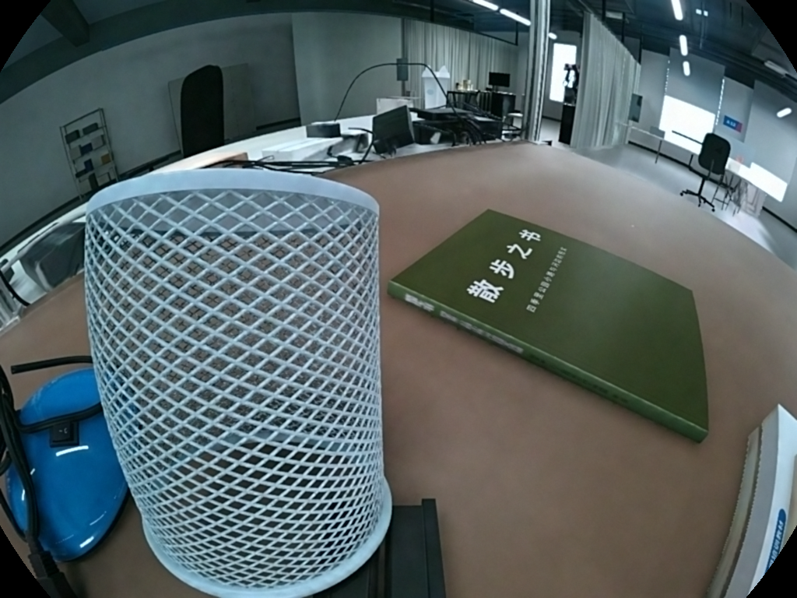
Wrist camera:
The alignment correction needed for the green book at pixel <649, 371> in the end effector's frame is 16.2cm right and 1.4cm up.
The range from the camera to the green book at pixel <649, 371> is 15.0cm.
